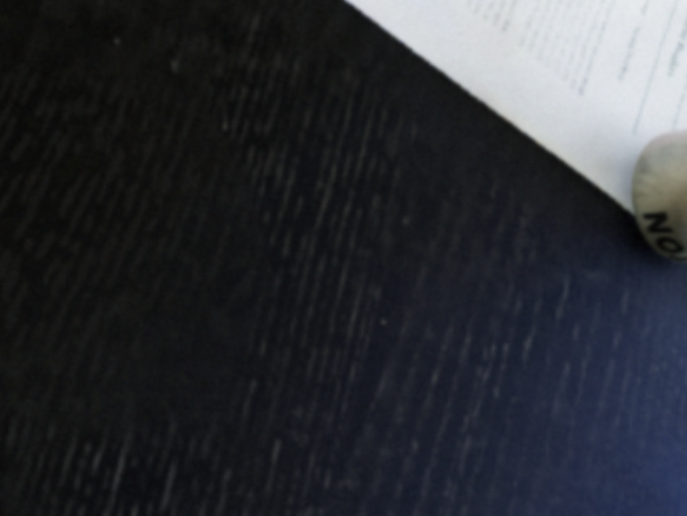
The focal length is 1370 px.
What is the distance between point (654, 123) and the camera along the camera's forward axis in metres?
0.533

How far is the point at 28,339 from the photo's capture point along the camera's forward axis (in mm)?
372

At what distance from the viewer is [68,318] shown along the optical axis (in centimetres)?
38.1

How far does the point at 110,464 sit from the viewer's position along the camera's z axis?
1.231 ft

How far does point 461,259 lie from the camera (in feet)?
1.522

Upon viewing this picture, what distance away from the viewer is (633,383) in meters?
0.488

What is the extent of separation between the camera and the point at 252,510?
0.394m
